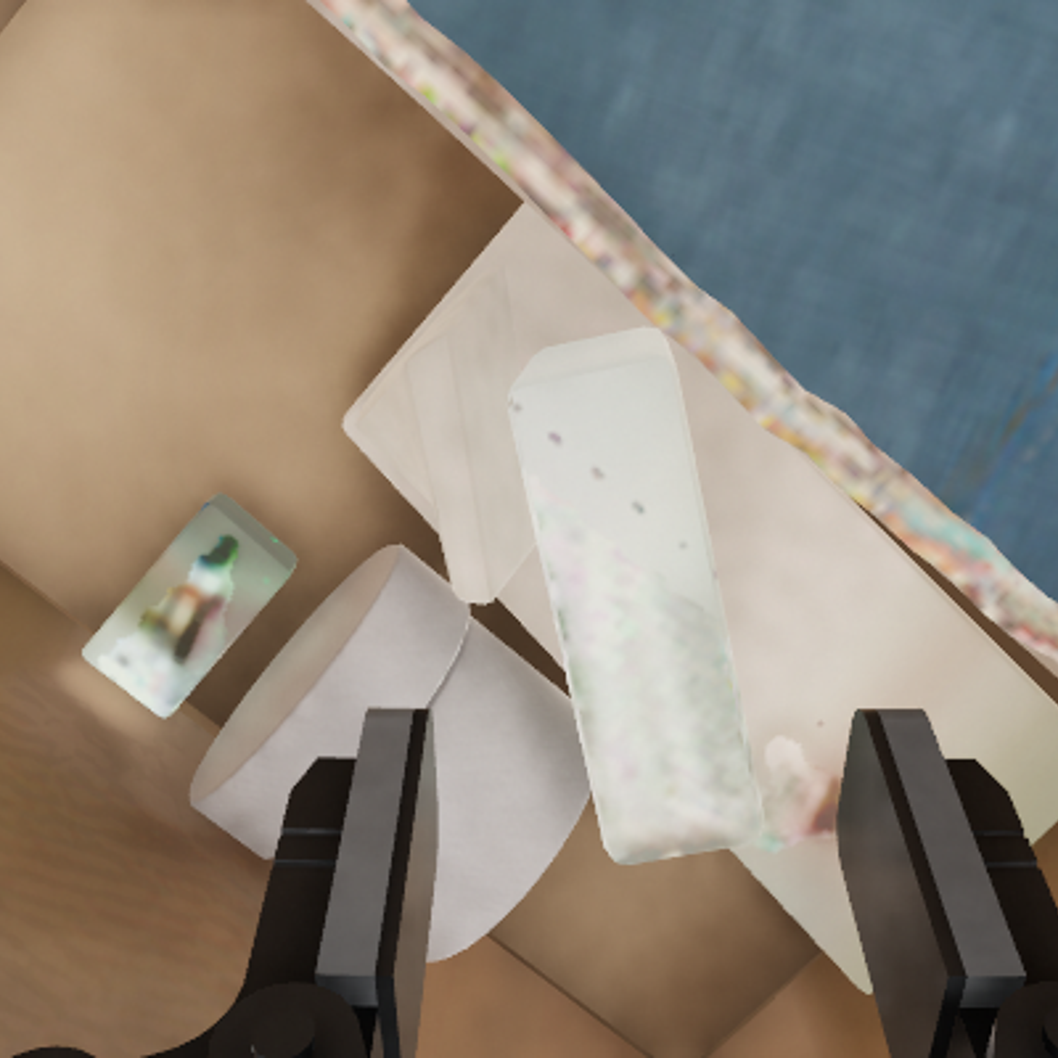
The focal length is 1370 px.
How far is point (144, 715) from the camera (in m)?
0.244
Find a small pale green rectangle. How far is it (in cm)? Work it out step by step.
Position in the image: (226, 593)
Edges: (121, 686), (261, 524)
Size in the image = sqrt((261 - 121)**2 + (686 - 524)**2) = 214 px
Physical size ~ 3.9 cm
Distance = focal length * physical size / size in the image = 1370 * 3.9 / 214 = 25.0 cm
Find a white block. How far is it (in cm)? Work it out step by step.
Position in the image: (620, 477)
Edges: (582, 338), (685, 854)
Size in the image = sqrt((685 - 582)**2 + (854 - 338)**2) = 526 px
Physical size ~ 7.2 cm
Distance = focal length * physical size / size in the image = 1370 * 7.2 / 526 = 18.8 cm
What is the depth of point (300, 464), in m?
0.245
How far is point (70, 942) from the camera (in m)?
0.190
